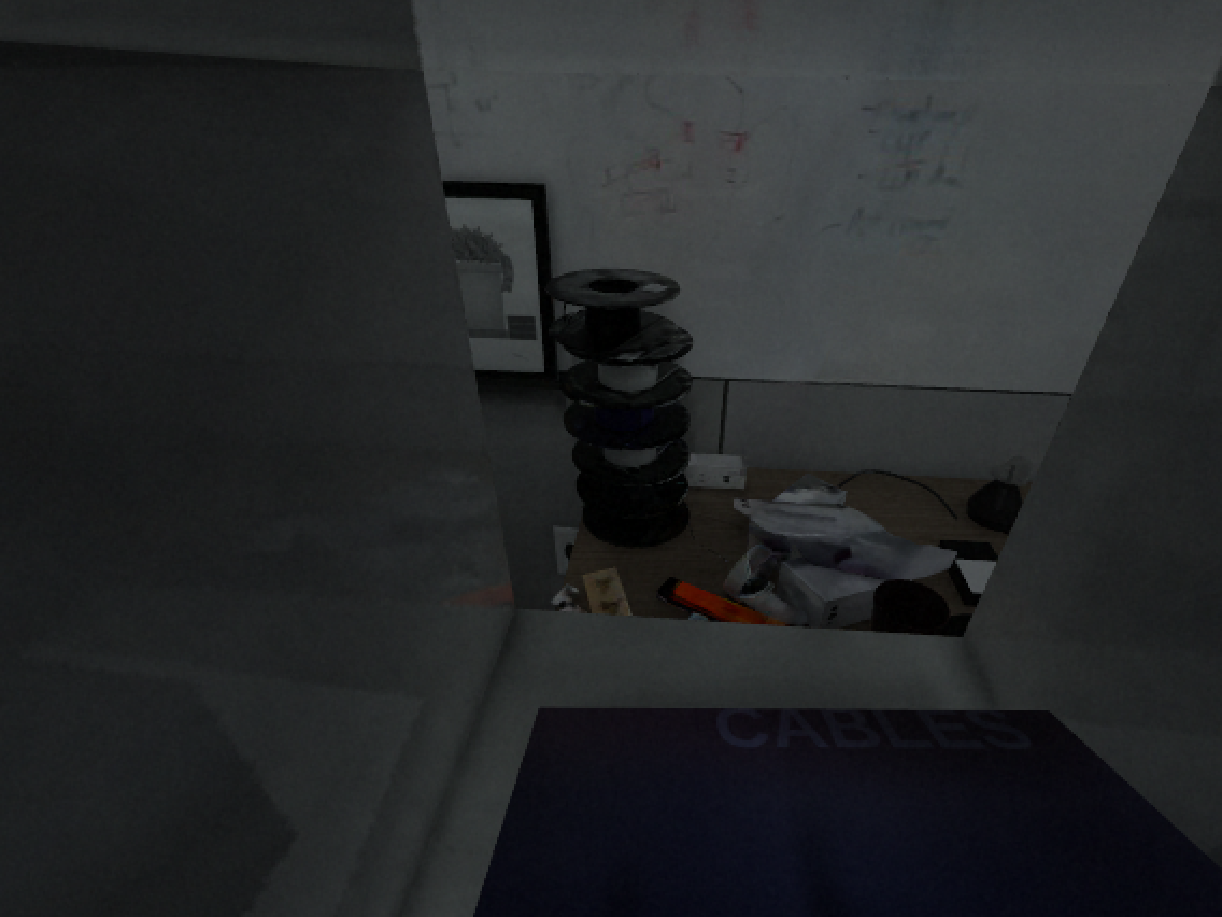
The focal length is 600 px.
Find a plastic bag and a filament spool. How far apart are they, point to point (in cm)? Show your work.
Plastic bag: pixel (863, 539), depth ≈ 93.1 cm
Filament spool: pixel (601, 328), depth ≈ 89.1 cm
Difference in the image plane ≈ 51.3 cm
Depth difference = 93.1 - 89.1 = 4.0 cm
Straight-line distance = √(difference in the image plane² + depth difference²) = √(51.3² + 4.0²) = 51.5 cm
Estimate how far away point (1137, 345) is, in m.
0.24
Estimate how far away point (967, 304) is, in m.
1.05
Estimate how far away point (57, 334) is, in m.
0.10
